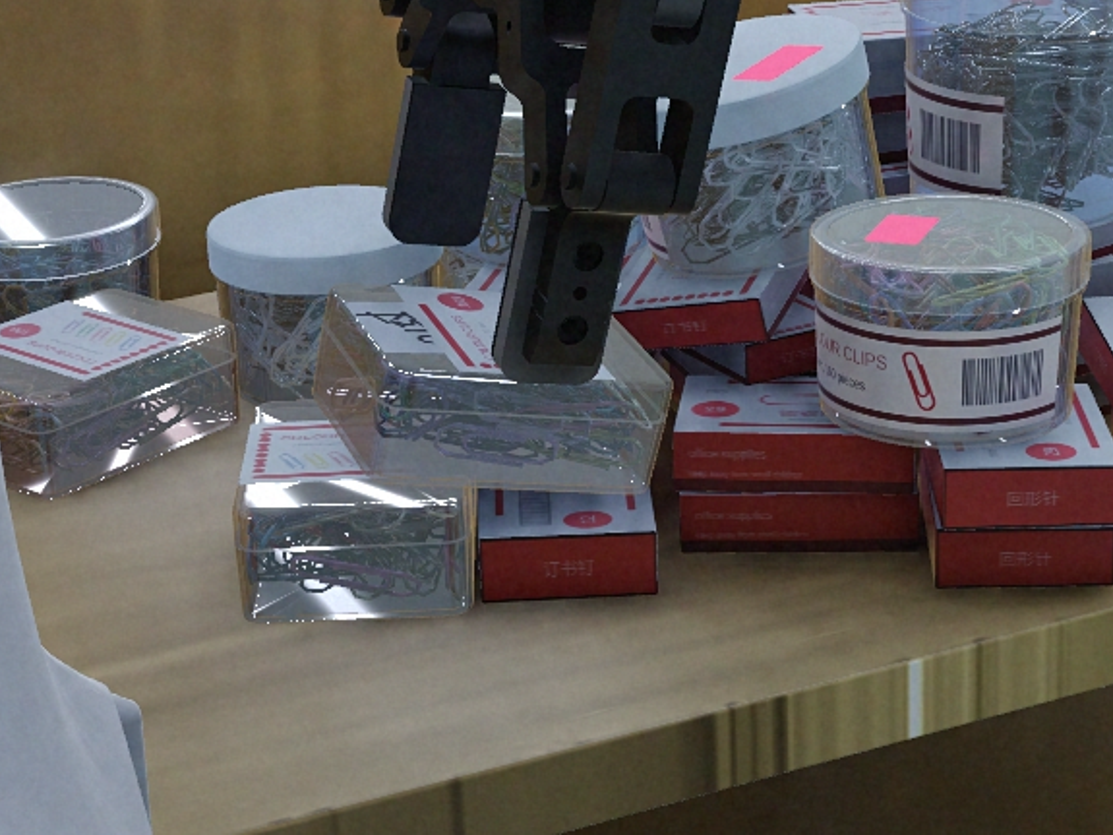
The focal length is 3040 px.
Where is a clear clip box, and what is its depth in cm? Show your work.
Pixel: (602, 458)
Edges: (311, 393), (648, 486)
Span in the image = sqrt((648 - 311)^2 + (486 - 393)^2) = 350 px
Physical span: about 7.7 cm
Depth = focal length * physical span / span in the image = 3040 * 7.7 / 350 = 66.9 cm
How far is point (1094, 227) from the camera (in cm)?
71.3
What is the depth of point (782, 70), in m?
0.683
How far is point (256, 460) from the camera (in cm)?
67.2
